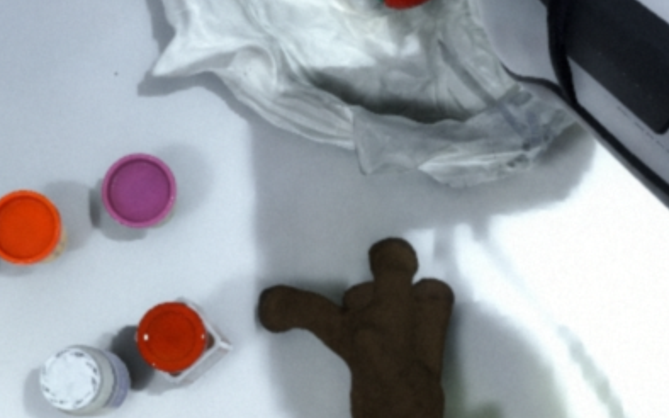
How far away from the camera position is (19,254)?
91.3cm

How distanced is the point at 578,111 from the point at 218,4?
453 mm

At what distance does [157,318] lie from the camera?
844 millimetres

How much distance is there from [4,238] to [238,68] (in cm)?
19.7

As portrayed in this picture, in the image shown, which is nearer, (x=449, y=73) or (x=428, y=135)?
(x=428, y=135)

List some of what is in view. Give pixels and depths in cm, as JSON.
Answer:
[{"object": "brown plush animal", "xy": [396, 342], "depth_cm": 85.6}]

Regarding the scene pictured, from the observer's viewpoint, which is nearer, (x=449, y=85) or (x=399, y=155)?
(x=399, y=155)

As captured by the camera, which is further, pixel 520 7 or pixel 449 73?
pixel 449 73

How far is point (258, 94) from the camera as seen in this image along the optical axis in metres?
0.921

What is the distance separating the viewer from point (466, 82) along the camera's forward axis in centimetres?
96.2

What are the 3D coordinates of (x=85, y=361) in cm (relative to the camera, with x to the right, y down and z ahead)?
(-16.0, 9.8, 86.5)

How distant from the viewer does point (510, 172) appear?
2.979ft

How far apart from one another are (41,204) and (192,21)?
162 mm

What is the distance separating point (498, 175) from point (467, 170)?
0.99 inches

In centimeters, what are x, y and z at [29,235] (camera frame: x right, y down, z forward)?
(-20.8, 1.8, 91.4)

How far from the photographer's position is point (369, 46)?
0.953 metres

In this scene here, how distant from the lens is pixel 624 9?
46.3 centimetres

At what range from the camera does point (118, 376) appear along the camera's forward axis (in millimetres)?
905
